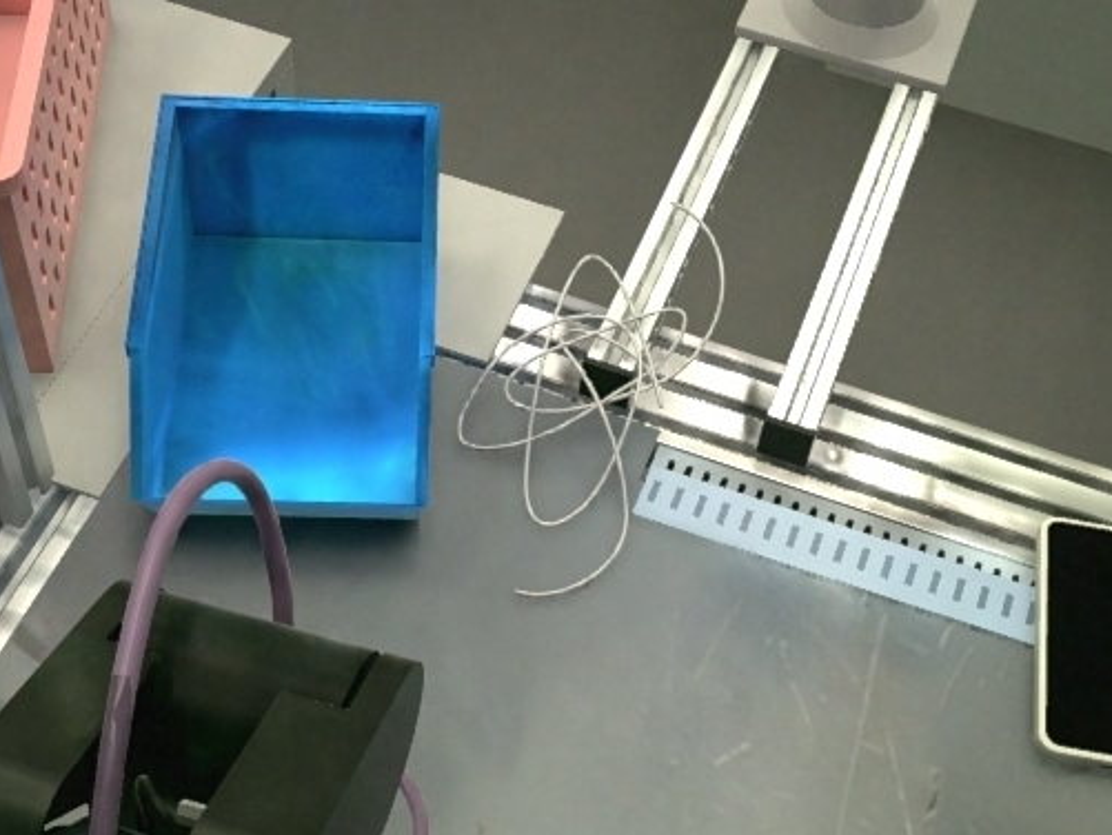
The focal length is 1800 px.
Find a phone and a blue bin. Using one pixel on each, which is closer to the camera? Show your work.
Phone: at (1097, 685), depth ≈ 97.8 cm
Blue bin: at (234, 343), depth ≈ 109.0 cm
Depths: 97.8 < 109.0
Closer to the camera: phone
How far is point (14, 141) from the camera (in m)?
0.949
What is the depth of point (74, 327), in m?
1.094
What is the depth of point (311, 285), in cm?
111.9
